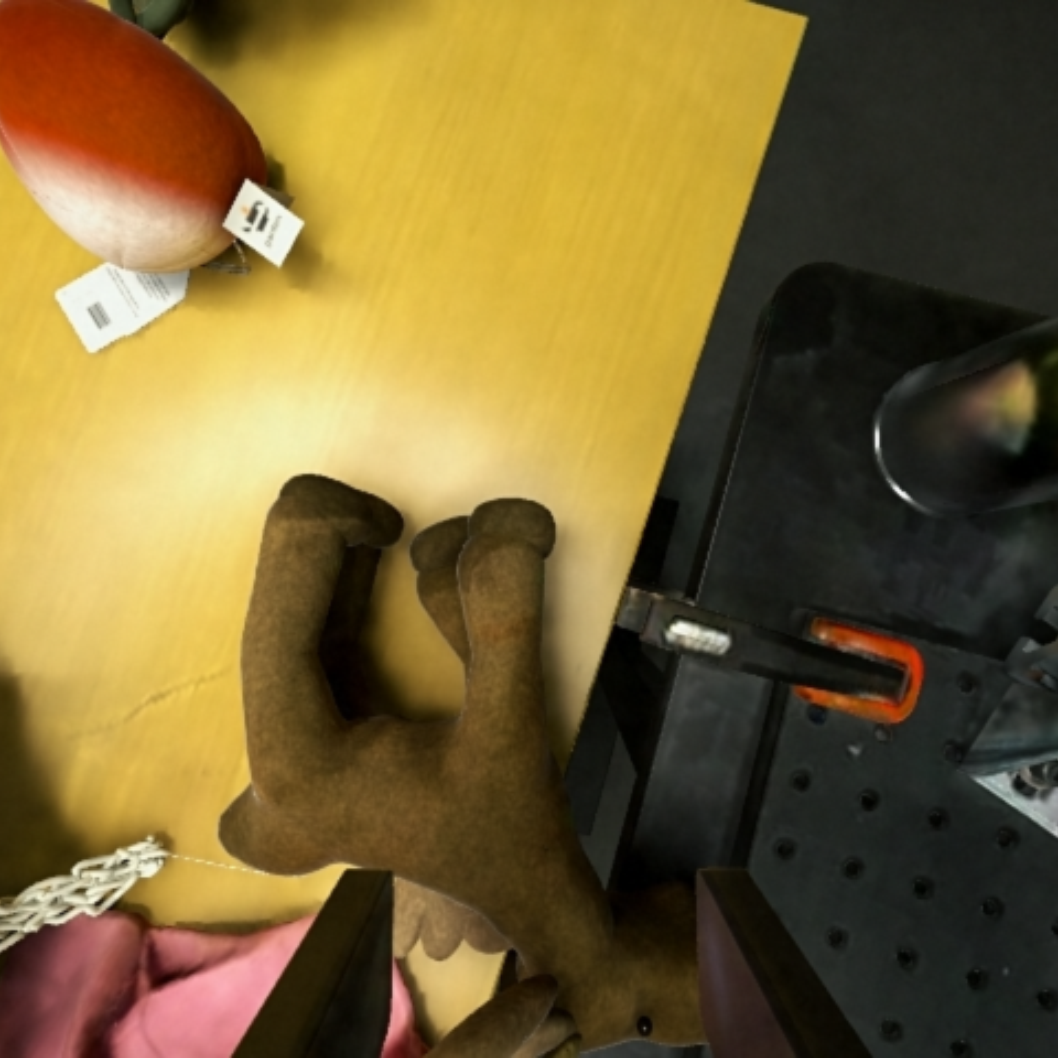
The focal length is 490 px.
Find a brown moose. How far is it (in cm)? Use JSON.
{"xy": [362, 790], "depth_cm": 14.2}
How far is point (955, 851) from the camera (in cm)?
18.1
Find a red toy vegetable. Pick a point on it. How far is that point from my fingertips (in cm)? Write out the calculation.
Where the fingertips would meet: at (544, 931), depth: about 7.2 cm
Red toy vegetable: at (47, 98), depth: about 14.7 cm
Forward = object depth - fingertip depth = 14.7 - 7.2 = 7.5 cm
Right of the fingertips: about -14.7 cm
Down from the fingertips: about -18.8 cm
Straight-line distance = sqrt(forward^2 + right^2 + down^2) = sqrt(7.5^2 + (-14.7)^2 + (-18.8)^2) = 25.0 cm
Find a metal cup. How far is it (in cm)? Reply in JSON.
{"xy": [944, 455], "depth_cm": 17.1}
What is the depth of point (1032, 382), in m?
0.139
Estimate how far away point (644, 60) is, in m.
0.214
